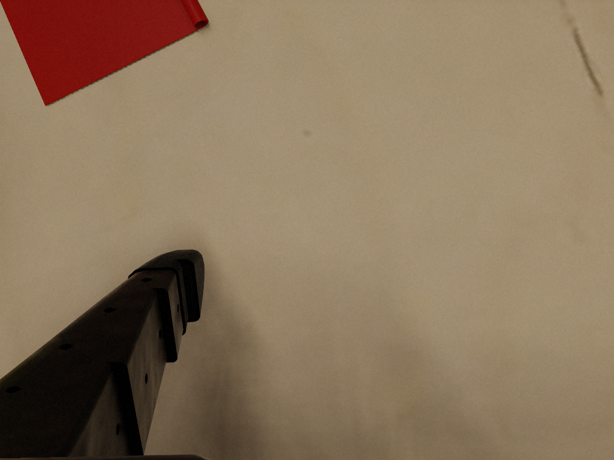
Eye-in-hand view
From where the picture was taken, the surface at x=538, y=105 is about 156 mm away.
The actual distance between the surface at x=403, y=454 and the surface at x=286, y=330 is close to 37 mm.
The surface at x=403, y=454 sits 152 mm from the camera.
The surface at x=341, y=133 appears at a camera distance of 161 mm.
The surface at x=286, y=330 is at a depth of 158 mm.
The z-distance from the camera to the surface at x=506, y=42 is 158 mm.
The surface at x=341, y=133 and the surface at x=469, y=415 are 68 mm apart.
The camera sees the surface at x=300, y=164 at a depth of 161 mm.
